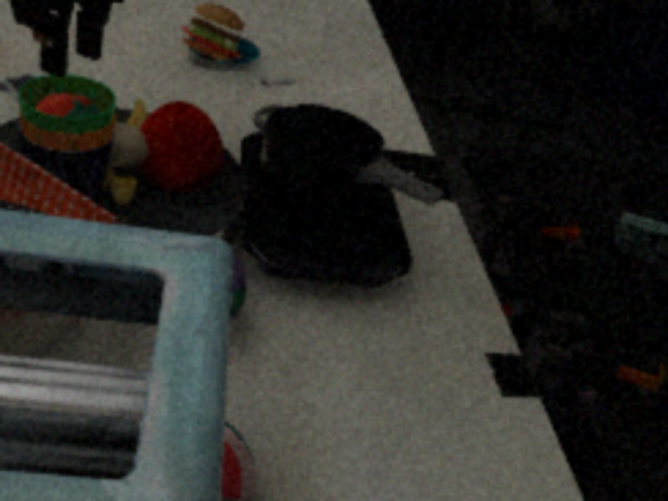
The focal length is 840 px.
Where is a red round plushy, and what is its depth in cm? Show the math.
Pixel: (173, 157)
Endpoints: (182, 101), (182, 190)
Apparent span = 190 - 101 = 89 px
Physical span ~ 8.4 cm
Depth = focal length * physical span / apparent span = 840 * 8.4 / 89 = 79.3 cm
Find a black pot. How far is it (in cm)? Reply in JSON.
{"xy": [302, 179], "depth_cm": 77.3}
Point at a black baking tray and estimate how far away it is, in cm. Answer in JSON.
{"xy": [346, 250], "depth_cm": 78.9}
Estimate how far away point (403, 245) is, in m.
0.77
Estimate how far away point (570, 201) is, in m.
0.96
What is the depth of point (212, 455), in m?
0.31
